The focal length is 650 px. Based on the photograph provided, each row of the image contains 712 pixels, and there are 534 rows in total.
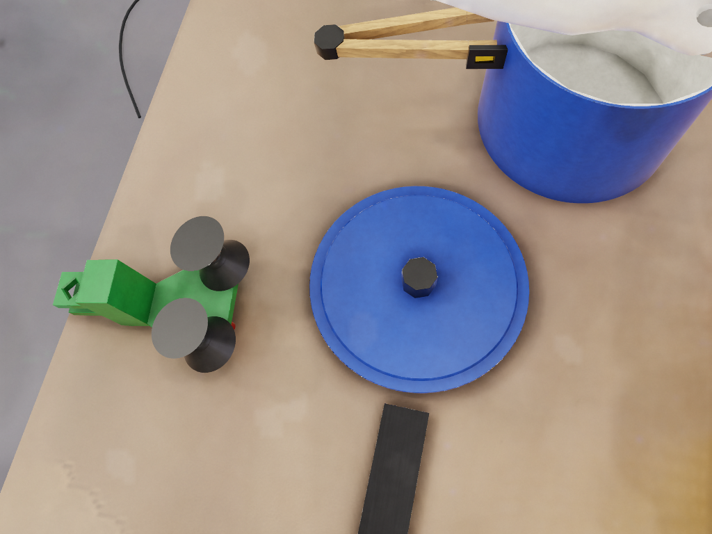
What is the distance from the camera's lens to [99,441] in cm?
46.4

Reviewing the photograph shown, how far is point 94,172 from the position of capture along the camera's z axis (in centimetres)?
156.4

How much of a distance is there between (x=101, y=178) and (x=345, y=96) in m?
1.17

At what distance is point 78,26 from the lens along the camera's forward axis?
1726 millimetres

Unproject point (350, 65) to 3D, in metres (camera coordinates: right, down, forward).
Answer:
(-0.005, -0.177, 0.573)

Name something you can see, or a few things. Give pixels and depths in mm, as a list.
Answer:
- green wheeled toy (203, 253): 440 mm
- saucepan lid (443, 260): 485 mm
- wooden utensil (360, 46): 452 mm

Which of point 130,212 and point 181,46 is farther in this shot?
point 181,46

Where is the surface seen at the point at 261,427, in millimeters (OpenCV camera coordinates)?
(-67, 114, 463)

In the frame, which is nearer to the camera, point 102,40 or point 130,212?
point 130,212

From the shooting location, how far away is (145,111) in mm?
1620

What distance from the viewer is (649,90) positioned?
0.55 meters

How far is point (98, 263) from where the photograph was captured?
0.45m

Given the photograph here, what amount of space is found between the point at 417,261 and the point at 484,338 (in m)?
0.07

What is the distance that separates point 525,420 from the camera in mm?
457

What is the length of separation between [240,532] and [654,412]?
0.974 feet

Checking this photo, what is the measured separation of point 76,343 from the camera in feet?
1.61

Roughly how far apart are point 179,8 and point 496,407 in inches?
63.03

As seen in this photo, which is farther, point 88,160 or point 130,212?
point 88,160
